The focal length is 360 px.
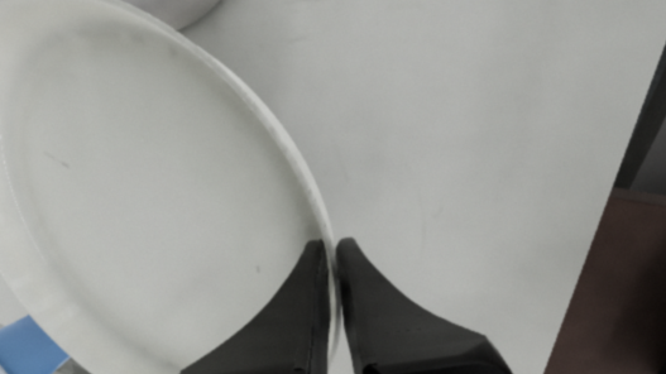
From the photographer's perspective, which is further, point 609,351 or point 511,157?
point 609,351

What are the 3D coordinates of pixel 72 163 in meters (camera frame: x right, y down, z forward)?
(-0.114, -0.010, 0.161)

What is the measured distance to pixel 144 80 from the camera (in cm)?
13.0

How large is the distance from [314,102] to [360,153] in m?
0.036

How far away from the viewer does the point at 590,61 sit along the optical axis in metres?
0.139

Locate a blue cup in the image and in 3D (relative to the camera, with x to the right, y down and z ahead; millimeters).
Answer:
(20, 365), at (-243, 140, 286)

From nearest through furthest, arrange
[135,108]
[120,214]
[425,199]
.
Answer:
[135,108] < [120,214] < [425,199]

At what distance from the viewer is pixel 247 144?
0.409 ft

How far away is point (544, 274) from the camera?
17.5cm

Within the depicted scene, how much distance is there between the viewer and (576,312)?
0.649ft

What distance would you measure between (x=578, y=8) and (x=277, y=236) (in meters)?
0.144

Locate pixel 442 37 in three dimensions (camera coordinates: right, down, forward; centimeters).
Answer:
(4.8, -6.6, 15.6)

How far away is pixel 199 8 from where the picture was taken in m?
0.190

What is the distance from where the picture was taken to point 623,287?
184mm

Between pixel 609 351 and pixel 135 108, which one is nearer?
pixel 135 108

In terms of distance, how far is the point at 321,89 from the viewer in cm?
18.6

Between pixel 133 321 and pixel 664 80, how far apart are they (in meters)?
0.301

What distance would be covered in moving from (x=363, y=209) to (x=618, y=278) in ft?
0.457
